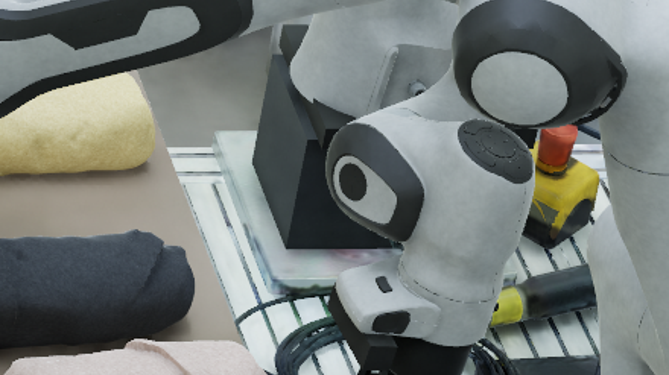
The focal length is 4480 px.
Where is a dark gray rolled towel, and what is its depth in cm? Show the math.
Location: (44, 281)
Endpoints: (92, 235), (99, 342)
Size in the image = √((99 - 92)² + (342 - 235)²) = 107 px
Actual size ≈ 9.1 cm
Depth = focal length · actual size / size in the image = 4480 · 9.1 / 107 = 381.0 cm
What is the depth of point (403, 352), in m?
3.741
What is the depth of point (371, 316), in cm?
369.1
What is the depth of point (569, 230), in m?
4.255
